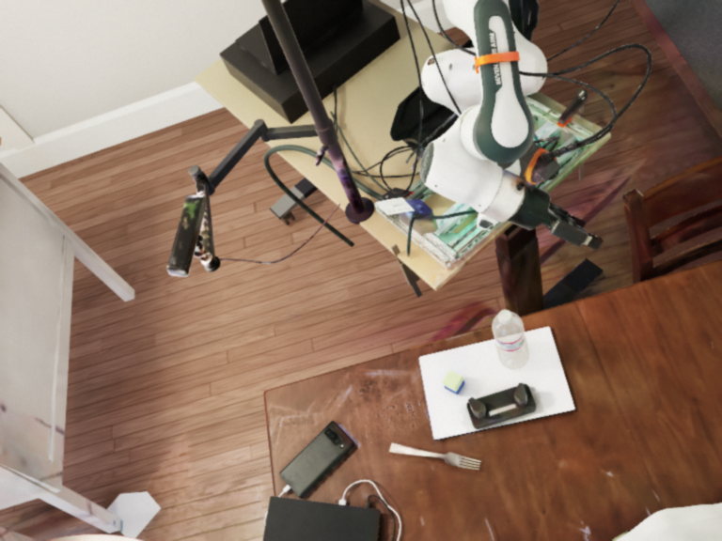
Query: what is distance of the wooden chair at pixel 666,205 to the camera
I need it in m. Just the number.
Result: 1.50
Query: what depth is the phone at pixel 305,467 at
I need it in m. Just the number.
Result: 1.55
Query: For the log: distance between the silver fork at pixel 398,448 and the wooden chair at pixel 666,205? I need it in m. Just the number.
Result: 0.77
